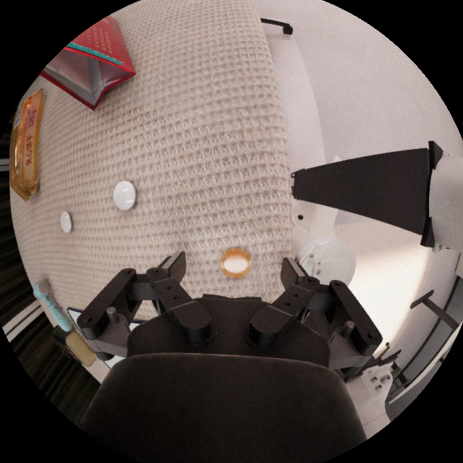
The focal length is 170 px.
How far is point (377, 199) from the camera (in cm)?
25.8
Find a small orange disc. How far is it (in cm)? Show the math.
Location: (231, 267)
Edges: (219, 262), (251, 262)
Size in pixels = 251 - 219 = 32 px
True size ≈ 2.9 cm
Depth = focal length · true size / size in pixels = 170 · 2.9 / 32 = 15.4 cm
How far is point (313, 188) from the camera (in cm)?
58.6
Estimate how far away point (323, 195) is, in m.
0.51
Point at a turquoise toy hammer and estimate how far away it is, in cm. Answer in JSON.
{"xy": [64, 318], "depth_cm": 20.0}
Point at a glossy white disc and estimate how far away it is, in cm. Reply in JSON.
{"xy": [127, 195], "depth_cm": 14.0}
